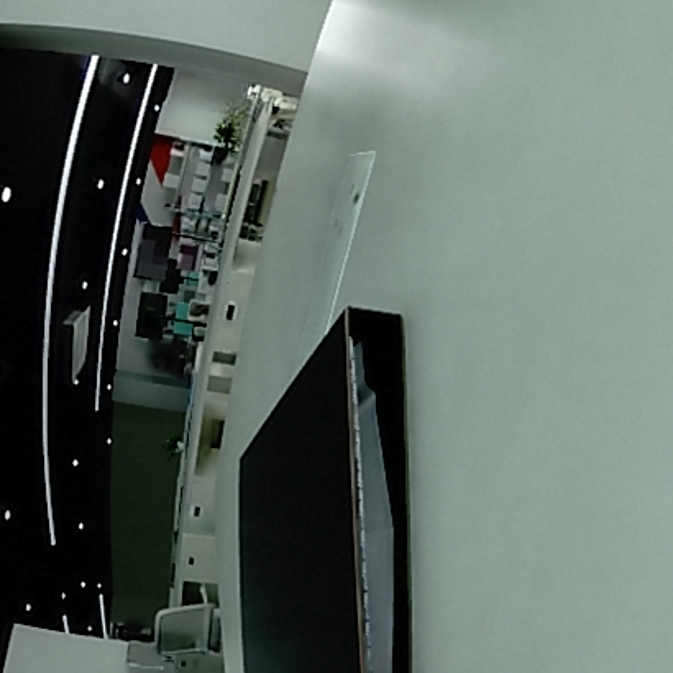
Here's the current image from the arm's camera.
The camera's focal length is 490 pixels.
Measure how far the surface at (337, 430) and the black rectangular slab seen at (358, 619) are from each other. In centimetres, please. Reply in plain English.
Around 7.7 cm.
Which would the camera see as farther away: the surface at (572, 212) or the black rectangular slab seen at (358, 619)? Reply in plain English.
Looks like the black rectangular slab seen at (358, 619).
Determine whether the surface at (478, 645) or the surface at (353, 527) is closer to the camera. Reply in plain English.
That's the surface at (478, 645).
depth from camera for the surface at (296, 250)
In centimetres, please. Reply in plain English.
The depth is 52.8 cm.
